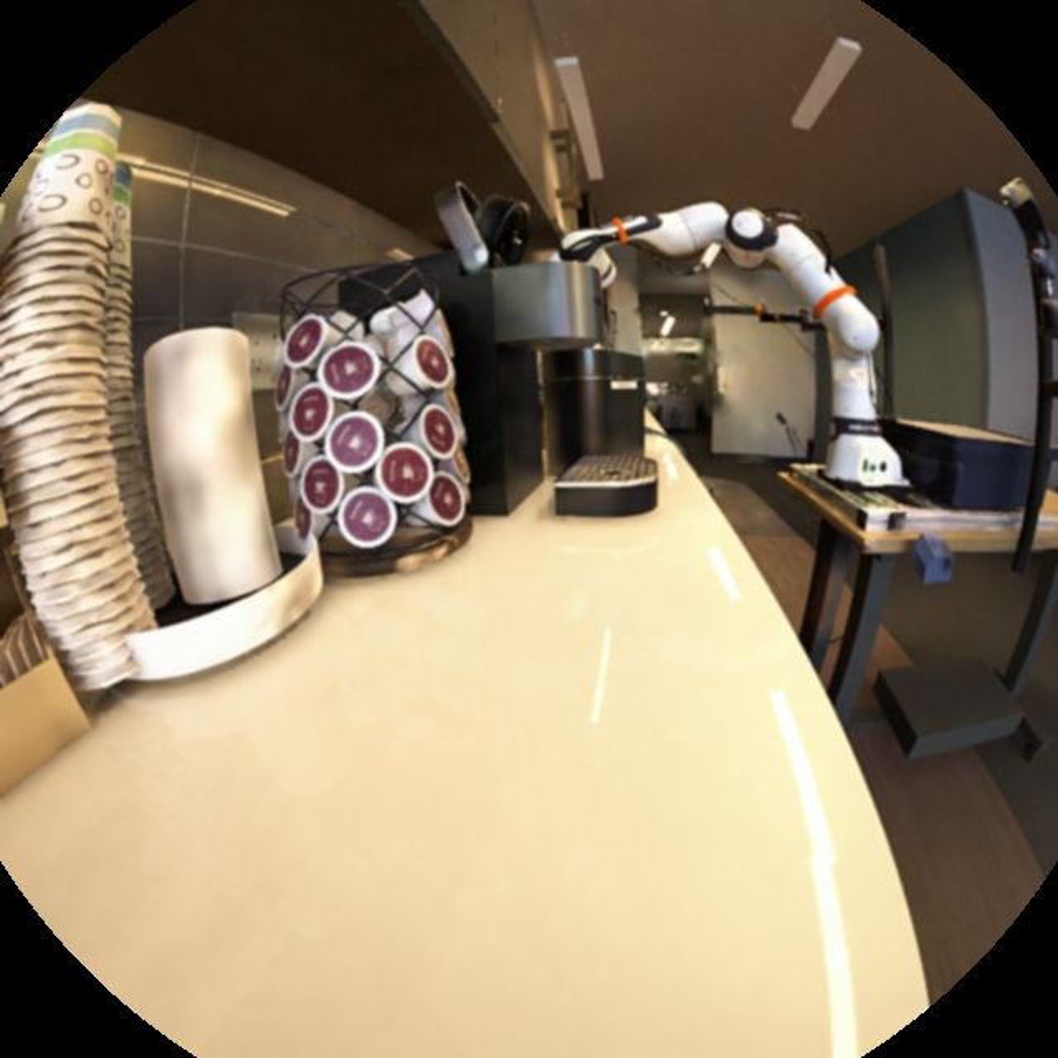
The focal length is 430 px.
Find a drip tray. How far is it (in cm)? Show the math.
Pixel: (612, 493)
Endpoints: (554, 486), (657, 486)
Apparent size = 657 − 554 = 103 px
True size ≈ 12.3 cm
Distance = focal length × true size / apparent size = 430 × 12.3 / 103 = 51.3 cm
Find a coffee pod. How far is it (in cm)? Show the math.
Pixel: (395, 480)
Endpoints: (403, 443), (403, 502)
Apparent size = 502 − 443 = 59 px
True size ≈ 5.0 cm
Distance = focal length × true size / apparent size = 430 × 5.0 / 59 = 36.4 cm
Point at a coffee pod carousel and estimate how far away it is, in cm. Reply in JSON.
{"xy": [381, 538], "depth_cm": 34.6}
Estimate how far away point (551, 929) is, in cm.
9.1
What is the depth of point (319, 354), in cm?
30.5
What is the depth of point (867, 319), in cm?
60.2
